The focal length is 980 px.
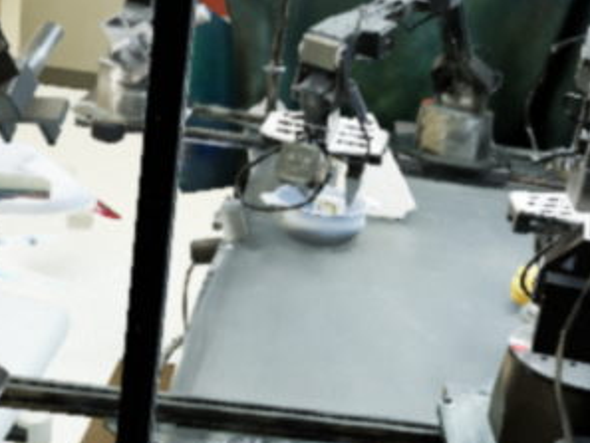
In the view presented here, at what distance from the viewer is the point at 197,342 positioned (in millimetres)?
963

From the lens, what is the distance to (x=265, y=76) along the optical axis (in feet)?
5.893

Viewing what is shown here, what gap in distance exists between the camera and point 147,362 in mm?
612

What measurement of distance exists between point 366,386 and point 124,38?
0.581m

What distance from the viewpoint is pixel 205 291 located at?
108.1 centimetres

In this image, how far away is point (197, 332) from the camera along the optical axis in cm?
98.3

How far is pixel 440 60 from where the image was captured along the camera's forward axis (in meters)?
1.596

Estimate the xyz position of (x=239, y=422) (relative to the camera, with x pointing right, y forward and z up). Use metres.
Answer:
(-0.044, 0.823, -0.164)

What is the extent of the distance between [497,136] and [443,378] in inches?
37.62

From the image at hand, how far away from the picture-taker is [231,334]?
986mm

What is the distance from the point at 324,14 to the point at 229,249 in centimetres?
68.1

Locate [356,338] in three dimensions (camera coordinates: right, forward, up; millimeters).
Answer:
(63, 1007, -119)

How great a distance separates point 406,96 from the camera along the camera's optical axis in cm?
181.8

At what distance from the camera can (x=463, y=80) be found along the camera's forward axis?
5.271 feet

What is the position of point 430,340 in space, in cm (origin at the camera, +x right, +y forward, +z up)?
(14.1, 102.0, -12.4)
